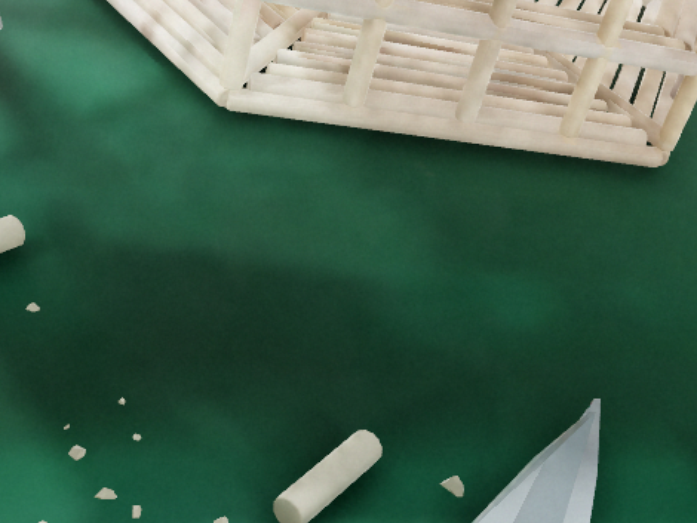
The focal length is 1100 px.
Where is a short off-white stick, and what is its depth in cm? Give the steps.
Location: (347, 465)
Edges: (278, 521), (377, 438)
Apparent size = √((377 - 278)² + (521 - 438)²) = 129 px
Actual size ≈ 1.6 cm
Distance from the camera = focal length × actual size / apparent size = 1100 × 1.6 / 129 = 13.6 cm
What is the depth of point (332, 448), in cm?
14.2
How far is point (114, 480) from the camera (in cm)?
12.7
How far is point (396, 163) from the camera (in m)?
0.204
